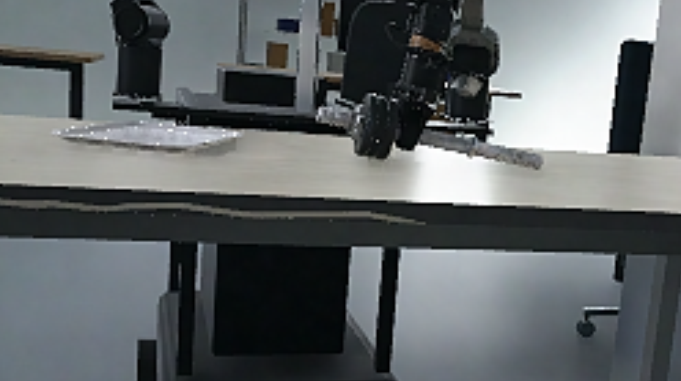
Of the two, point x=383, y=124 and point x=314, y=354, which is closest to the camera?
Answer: point x=383, y=124
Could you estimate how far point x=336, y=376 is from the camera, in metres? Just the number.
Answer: 1.96
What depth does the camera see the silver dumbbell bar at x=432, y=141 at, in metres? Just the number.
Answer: 1.44
